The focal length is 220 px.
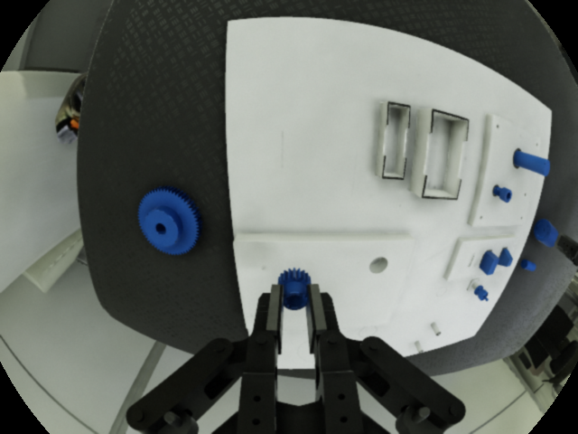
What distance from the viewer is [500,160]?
5.46 inches

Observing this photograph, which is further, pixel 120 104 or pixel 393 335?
pixel 393 335

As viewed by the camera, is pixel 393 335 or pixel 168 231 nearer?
pixel 168 231

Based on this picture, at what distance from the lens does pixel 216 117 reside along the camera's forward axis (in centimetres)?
14.7

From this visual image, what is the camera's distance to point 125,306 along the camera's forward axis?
230 millimetres

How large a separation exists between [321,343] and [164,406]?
0.070 metres

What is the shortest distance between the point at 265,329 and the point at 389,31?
8.33 inches

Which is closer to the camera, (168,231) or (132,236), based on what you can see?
(168,231)

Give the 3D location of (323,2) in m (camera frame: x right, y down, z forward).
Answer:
(0.026, -0.161, 0.110)

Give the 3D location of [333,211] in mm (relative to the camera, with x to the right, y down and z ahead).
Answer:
(35, -5, 169)

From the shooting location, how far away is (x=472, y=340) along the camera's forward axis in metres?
0.281

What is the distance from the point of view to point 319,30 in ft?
0.380

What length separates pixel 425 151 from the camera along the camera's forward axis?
13.3 centimetres

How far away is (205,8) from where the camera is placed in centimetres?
11.0

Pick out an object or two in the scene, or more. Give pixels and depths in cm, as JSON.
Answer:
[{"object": "blue peg", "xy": [524, 160], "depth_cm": 12.3}, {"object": "large blue gear", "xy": [174, 235], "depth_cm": 16.2}]

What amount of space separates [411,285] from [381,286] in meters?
0.049

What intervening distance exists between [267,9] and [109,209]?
23.0 centimetres

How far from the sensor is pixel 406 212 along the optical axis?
0.170 metres
